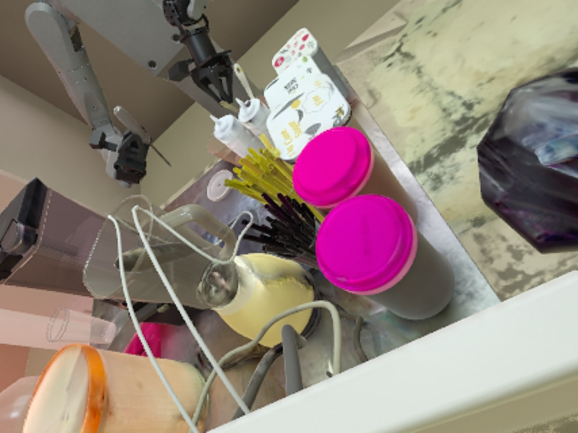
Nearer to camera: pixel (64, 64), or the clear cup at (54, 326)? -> That would be the clear cup at (54, 326).
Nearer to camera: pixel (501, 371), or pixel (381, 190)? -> That would be pixel (501, 371).
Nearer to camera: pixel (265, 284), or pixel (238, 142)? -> That would be pixel (265, 284).
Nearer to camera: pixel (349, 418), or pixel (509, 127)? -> That would be pixel (349, 418).
